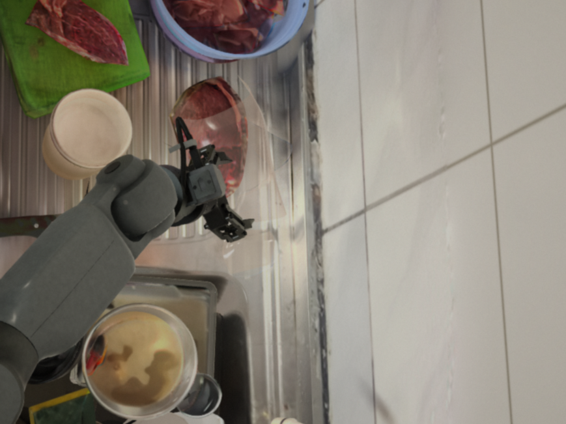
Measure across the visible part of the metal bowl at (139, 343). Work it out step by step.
Physical span ≈ 16.3 cm
Edges: (139, 302), (139, 419)
Span in the image = 419 − 302 = 117 px
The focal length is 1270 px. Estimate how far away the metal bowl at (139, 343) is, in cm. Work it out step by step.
Distance from the camera = focal length × physical span / span in the image = 1270 × 16.3 / 117 = 176.9 cm
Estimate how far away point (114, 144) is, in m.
1.741
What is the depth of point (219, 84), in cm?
191.5
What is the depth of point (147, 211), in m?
1.476
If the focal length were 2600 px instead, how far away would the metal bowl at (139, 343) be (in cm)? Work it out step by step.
Distance from the camera = focal length × physical span / span in the image = 2600 × 16.3 / 117 = 362.2 cm
